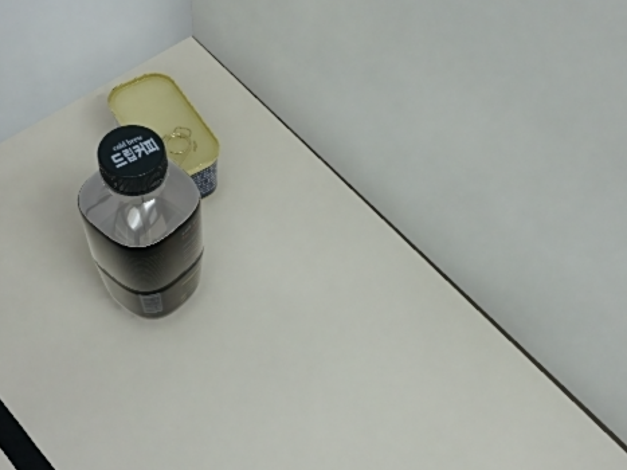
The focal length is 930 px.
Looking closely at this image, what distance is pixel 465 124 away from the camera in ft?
1.922

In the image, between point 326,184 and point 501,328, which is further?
point 326,184

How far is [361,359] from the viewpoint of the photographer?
0.673 metres

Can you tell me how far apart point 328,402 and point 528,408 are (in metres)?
0.144

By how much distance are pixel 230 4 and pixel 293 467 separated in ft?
1.176

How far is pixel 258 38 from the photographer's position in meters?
0.735

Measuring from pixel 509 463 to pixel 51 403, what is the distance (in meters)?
0.315

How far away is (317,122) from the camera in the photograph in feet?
2.422

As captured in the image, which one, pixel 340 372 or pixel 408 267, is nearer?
pixel 340 372

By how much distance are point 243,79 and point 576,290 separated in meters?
0.349

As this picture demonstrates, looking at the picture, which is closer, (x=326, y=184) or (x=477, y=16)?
(x=477, y=16)

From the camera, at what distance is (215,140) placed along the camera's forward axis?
2.316 feet

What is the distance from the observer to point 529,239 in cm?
60.2

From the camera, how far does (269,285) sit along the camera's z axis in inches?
27.57

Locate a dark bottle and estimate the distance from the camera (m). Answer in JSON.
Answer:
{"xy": [129, 254], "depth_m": 0.584}

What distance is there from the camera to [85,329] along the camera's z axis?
0.673 meters

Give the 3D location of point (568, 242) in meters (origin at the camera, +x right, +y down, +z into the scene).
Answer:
(0.158, 0.005, 0.571)

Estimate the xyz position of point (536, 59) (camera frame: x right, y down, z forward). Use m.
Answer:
(0.121, -0.095, 0.502)
